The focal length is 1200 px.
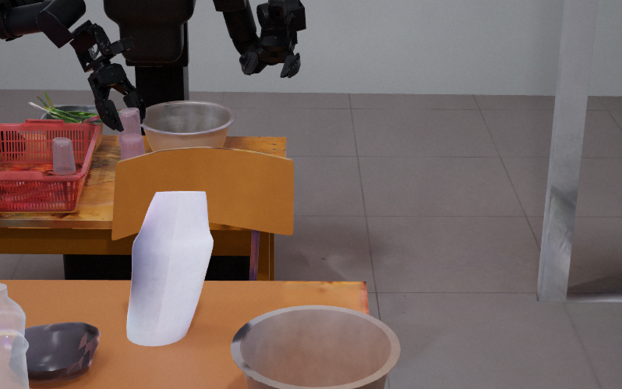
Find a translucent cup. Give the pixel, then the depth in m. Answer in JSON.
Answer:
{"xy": [59, 146], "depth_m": 3.212}

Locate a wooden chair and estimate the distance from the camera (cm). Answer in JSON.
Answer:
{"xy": [231, 174], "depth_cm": 286.8}

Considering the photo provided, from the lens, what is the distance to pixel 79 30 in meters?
3.03

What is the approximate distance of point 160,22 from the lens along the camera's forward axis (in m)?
3.46

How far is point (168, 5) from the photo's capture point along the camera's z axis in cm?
342.9

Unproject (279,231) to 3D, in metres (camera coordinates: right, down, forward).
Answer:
(-0.075, 0.089, 2.874)

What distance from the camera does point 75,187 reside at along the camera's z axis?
299.6 centimetres

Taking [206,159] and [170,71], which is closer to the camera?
[206,159]

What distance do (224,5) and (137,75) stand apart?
1.411 feet

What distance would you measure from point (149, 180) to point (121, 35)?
796 millimetres

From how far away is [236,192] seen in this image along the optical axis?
287.9cm

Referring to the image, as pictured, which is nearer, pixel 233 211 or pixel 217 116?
pixel 233 211

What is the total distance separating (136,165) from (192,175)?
0.13m

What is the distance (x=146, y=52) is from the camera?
11.547ft

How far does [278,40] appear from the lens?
10.747 ft

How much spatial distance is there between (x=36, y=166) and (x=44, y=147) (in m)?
0.06

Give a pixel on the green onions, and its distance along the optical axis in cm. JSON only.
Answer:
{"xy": [65, 119], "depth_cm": 338.1}

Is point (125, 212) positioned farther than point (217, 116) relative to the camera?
No

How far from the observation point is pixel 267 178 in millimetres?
2846

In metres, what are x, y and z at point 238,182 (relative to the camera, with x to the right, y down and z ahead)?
(-0.172, -0.030, 2.869)
